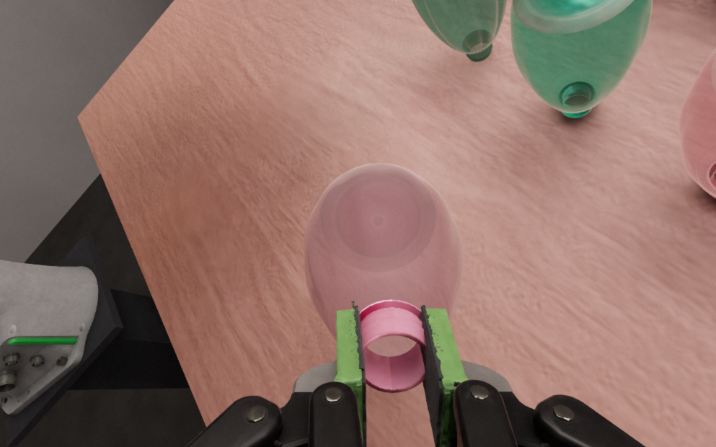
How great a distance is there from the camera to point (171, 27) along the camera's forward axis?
0.751 m

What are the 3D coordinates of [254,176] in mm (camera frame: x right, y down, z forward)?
(-132, -60, 516)

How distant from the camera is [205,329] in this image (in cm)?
46.9

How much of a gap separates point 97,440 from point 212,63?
157.1 centimetres

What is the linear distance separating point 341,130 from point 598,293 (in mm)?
307

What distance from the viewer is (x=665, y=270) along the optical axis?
0.290m

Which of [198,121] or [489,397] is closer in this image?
[489,397]

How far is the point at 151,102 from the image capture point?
27.31 inches

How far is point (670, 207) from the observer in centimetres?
30.0

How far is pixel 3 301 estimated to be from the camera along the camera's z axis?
19.33 inches

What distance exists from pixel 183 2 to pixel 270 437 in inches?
34.41

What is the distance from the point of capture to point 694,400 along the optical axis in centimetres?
26.0

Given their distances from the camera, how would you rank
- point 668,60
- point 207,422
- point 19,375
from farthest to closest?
point 19,375 → point 207,422 → point 668,60

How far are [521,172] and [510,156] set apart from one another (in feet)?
0.066

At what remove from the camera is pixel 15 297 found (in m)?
0.502

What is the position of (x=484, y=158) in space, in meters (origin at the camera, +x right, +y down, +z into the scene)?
(0.119, -0.061, 0.381)

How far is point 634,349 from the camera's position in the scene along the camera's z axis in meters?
0.283

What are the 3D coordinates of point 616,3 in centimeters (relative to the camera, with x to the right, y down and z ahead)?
(14.6, -12.4, 22.8)

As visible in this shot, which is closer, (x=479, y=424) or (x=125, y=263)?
(x=479, y=424)

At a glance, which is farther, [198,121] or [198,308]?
[198,121]

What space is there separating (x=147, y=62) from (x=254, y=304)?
0.564 metres

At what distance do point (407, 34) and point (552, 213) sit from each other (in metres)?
0.275

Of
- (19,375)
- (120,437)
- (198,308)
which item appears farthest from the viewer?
(120,437)
